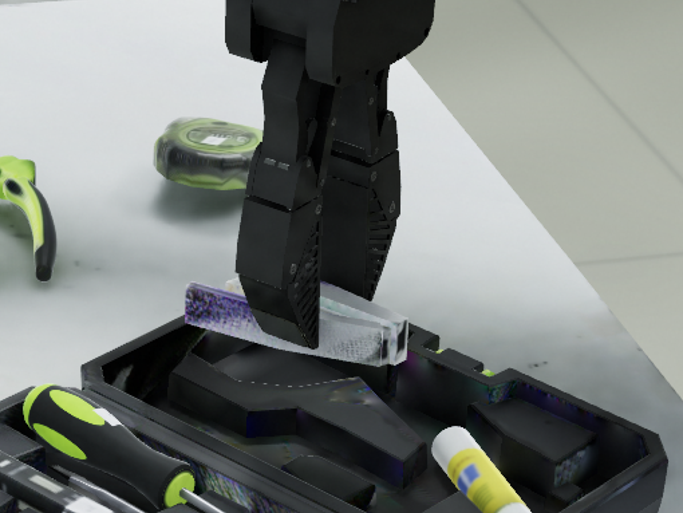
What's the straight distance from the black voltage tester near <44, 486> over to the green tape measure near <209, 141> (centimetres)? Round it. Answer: 36 cm.
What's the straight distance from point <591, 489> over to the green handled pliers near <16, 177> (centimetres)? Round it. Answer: 39 cm.
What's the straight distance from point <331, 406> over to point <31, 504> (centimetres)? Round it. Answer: 17 cm.
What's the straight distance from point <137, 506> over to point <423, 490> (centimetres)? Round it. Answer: 14 cm.
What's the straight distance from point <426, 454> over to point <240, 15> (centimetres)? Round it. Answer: 24 cm.
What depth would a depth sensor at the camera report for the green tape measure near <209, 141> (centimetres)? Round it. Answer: 159 cm.
